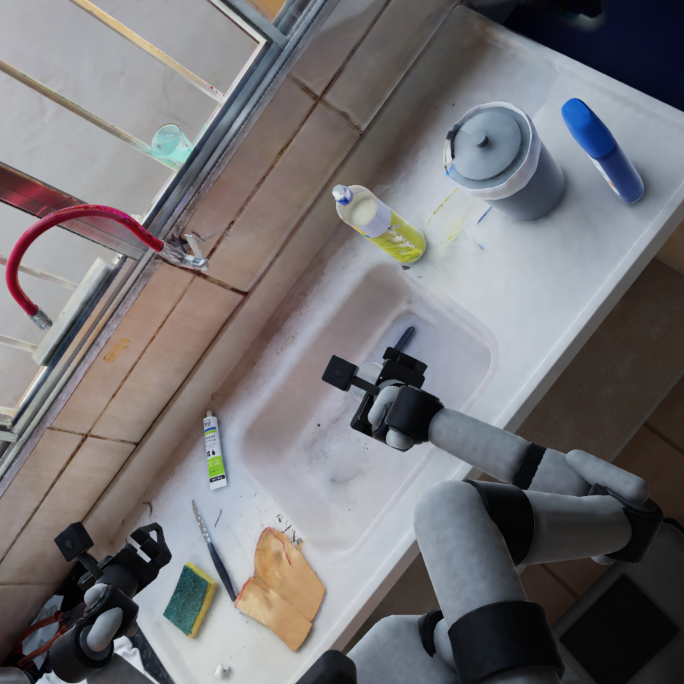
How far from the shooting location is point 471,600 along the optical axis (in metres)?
0.80

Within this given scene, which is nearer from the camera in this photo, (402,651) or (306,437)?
(402,651)

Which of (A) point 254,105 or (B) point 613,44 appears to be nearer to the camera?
(A) point 254,105

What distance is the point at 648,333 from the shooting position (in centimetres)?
181.3

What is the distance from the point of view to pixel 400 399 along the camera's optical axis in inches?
44.42

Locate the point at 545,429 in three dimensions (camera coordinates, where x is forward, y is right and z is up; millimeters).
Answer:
(1877, 440, -190)

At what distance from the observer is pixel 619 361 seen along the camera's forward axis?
6.005ft

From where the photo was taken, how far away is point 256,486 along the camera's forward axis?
1.51 meters

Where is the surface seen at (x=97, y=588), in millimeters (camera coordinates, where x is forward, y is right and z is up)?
(1152, -325, -328)

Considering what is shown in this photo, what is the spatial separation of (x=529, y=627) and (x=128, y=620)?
0.58 metres

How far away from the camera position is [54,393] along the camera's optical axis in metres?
1.42

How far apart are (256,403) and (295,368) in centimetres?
9.7

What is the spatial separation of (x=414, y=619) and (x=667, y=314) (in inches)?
46.31

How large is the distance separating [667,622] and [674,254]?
73.0 centimetres

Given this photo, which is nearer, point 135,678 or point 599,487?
point 599,487

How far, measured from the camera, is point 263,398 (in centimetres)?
155.1

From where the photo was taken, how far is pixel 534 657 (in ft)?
2.49

